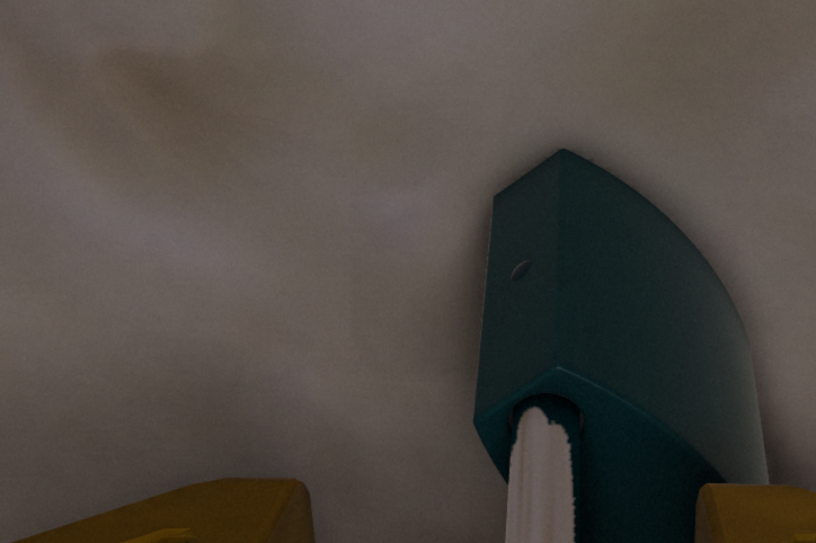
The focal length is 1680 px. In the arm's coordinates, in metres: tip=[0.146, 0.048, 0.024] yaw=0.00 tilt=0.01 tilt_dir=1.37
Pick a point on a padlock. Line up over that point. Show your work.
Padlock: at (609, 345)
Going straight down, the gripper lands at: (519, 332)
Error right in the image ≈ 0.006 m
Error up in the image ≈ 0.003 m
Image right, in the arm's axes = (cos(yaw), sin(yaw)) = (cos(0.00), sin(0.00)) = (1.000, 0.000)
Image up, in the arm's axes = (-sin(yaw), cos(yaw)) = (0.000, 1.000)
Move = error right × image right + error up × image up = 0.006 × (1.000, 0.000) + 0.003 × (0.000, 1.000) = (0.006, 0.003) m
New position = tip + move = (0.146, 0.048) + (0.006, 0.003) = (0.152, 0.051) m
Distance to move = √(0.006² + 0.003²) = 0.007 m
Lined up before moving (within 0.02 m)? 0.007 < 0.02, so yes
